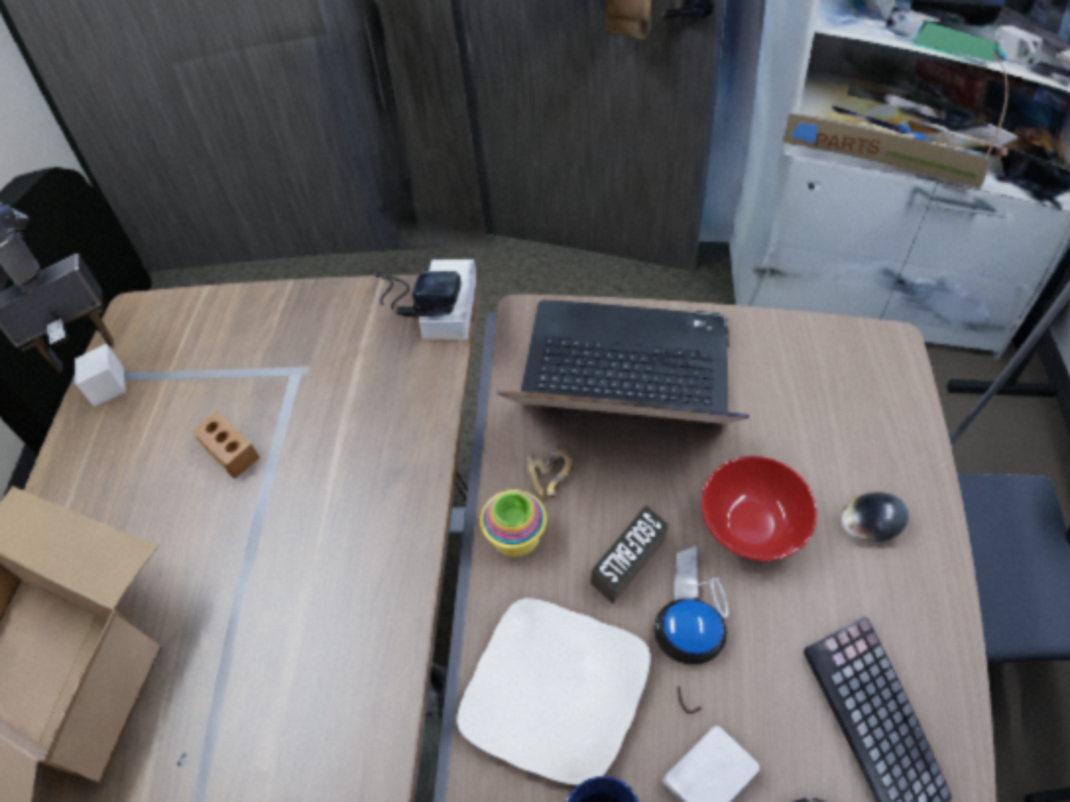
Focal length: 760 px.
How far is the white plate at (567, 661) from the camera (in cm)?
94.2
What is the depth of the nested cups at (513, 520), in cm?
97.4
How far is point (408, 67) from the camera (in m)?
1.934
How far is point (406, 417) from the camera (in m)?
1.092
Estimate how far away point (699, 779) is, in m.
0.810
